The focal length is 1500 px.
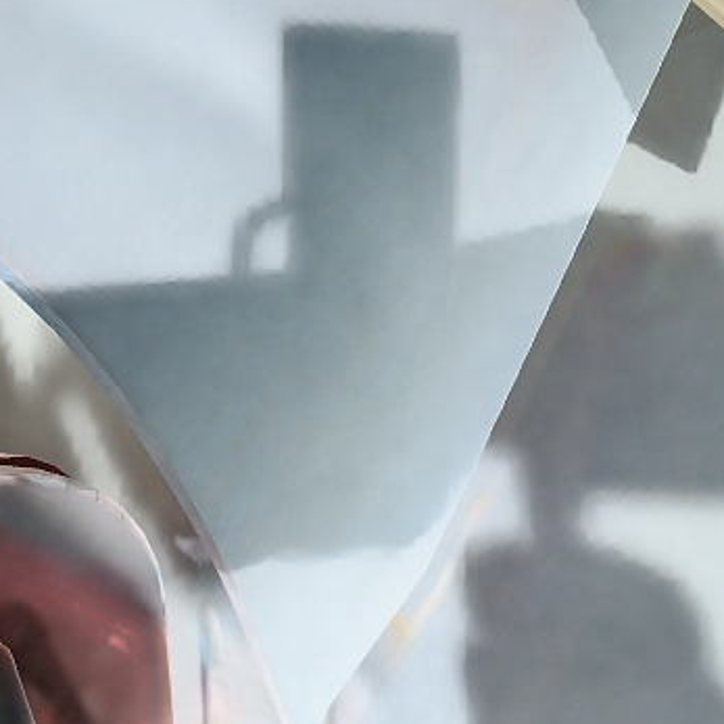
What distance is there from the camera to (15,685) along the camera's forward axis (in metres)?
0.378

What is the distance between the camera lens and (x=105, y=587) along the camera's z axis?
17.62 inches

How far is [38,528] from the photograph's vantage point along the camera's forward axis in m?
0.439

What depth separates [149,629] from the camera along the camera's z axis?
1.488 feet

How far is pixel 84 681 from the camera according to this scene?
1.439 feet

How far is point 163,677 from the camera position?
455mm

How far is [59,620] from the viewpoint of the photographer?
43.8cm

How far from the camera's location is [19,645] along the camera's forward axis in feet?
1.410
